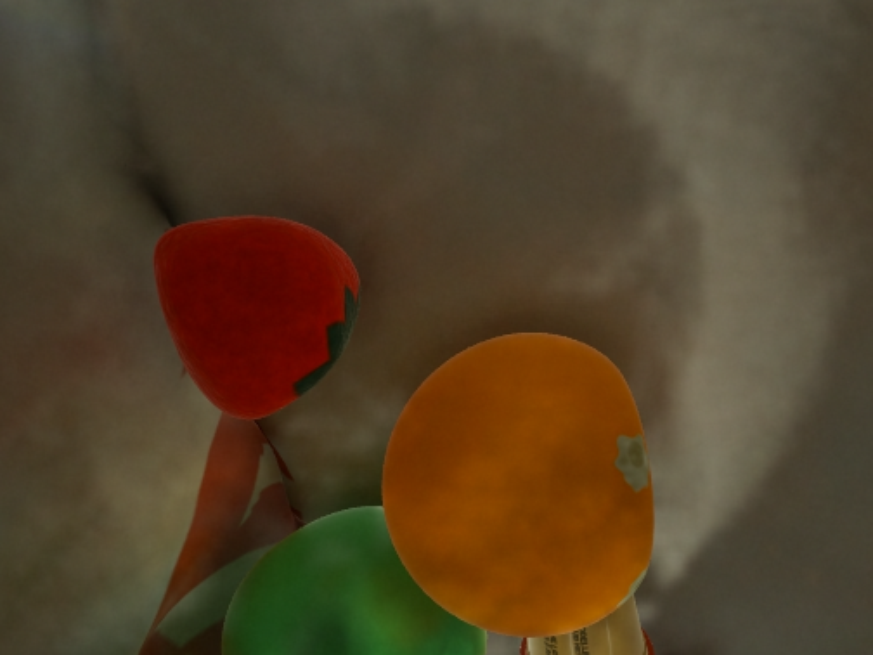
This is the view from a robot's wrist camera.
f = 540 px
Question: Looking at the picture, what's the actual width of the orange at column 499, row 492, in mm?
Answer: 60 mm.

Question: With the gripper opened to 100 mm, will the toy strawberry at column 243, row 302 fit between the fingers? Return a boolean.
Answer: True

Question: What's the range from the camera to the orange at column 499, row 492, in mm?
Answer: 107 mm.

